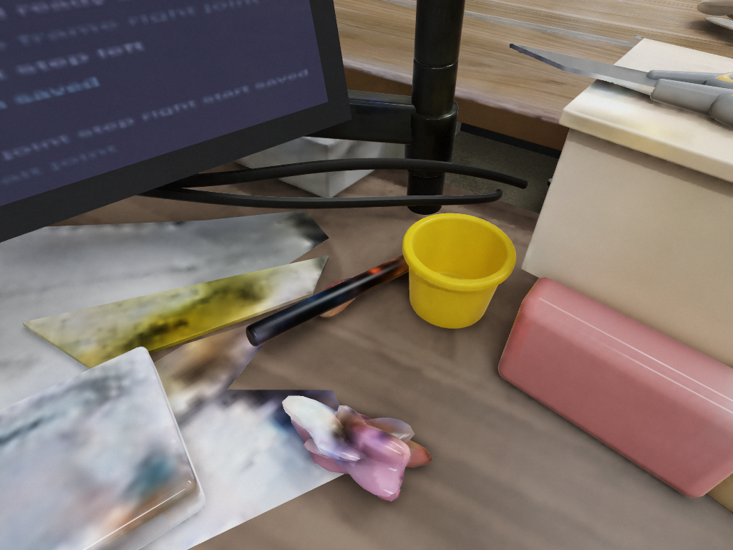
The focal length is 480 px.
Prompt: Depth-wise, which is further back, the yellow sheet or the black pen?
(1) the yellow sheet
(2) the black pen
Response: 1

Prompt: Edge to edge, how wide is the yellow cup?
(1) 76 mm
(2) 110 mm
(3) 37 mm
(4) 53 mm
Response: 1

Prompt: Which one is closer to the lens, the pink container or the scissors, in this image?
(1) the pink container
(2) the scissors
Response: 2

